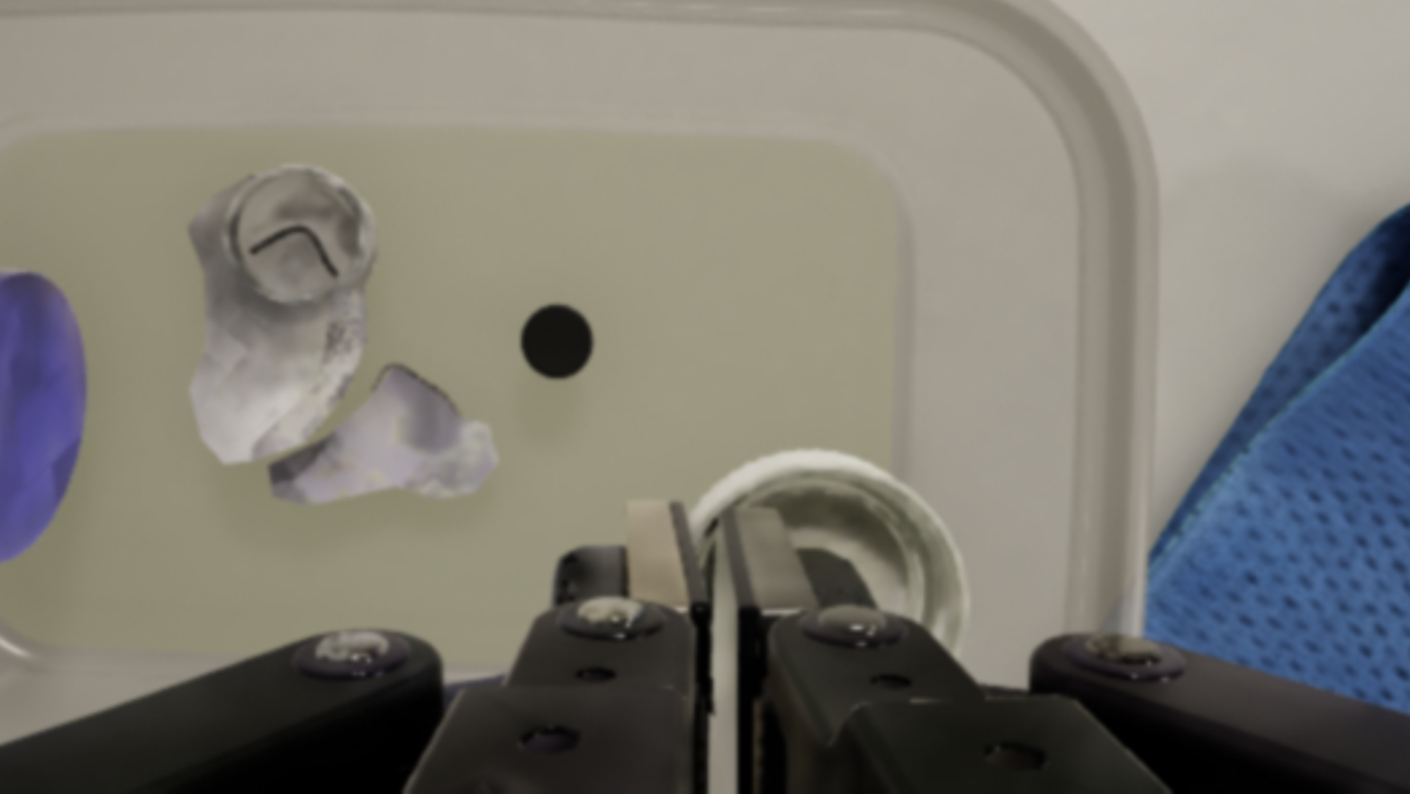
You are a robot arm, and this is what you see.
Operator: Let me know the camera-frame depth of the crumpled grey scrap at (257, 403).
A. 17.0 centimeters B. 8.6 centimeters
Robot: A
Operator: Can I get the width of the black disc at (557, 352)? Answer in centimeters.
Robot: 1.0 centimeters
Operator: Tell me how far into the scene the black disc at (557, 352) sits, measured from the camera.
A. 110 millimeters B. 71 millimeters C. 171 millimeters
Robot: C
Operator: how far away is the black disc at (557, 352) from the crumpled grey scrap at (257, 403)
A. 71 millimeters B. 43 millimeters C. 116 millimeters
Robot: B
